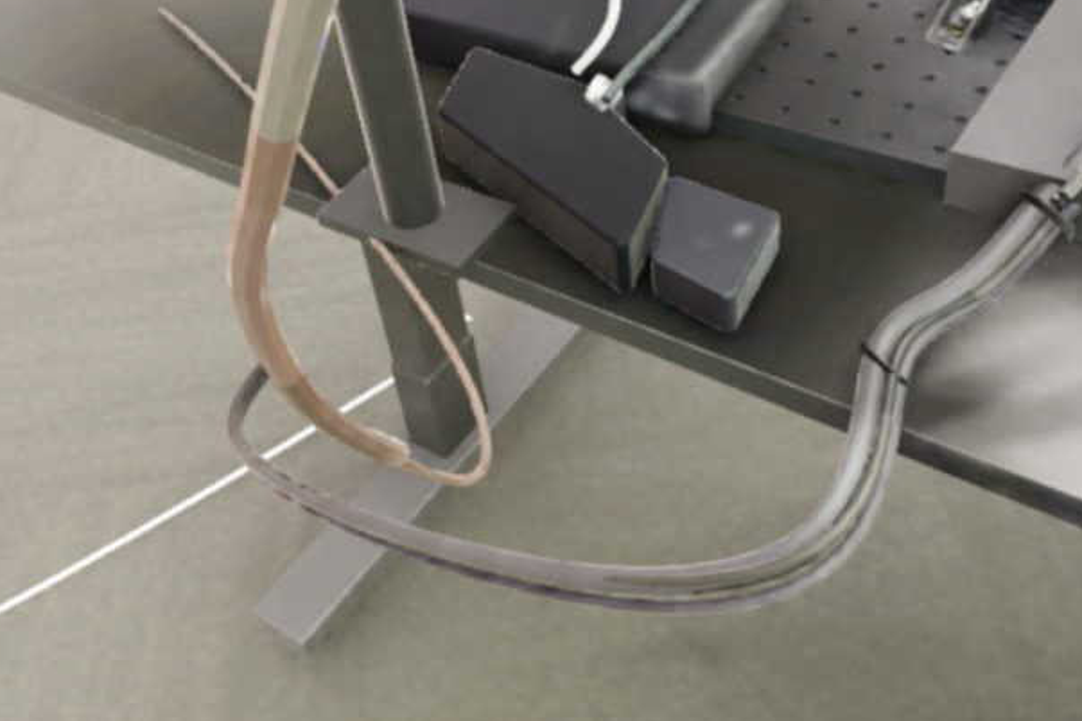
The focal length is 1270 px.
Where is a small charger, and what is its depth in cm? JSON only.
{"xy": [706, 268], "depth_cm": 54.0}
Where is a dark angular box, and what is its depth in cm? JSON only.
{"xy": [485, 122], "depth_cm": 62.7}
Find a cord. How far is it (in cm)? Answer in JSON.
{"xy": [666, 608], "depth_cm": 50.9}
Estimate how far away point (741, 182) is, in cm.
61.0
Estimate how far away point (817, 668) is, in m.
1.222
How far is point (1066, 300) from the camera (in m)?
0.524
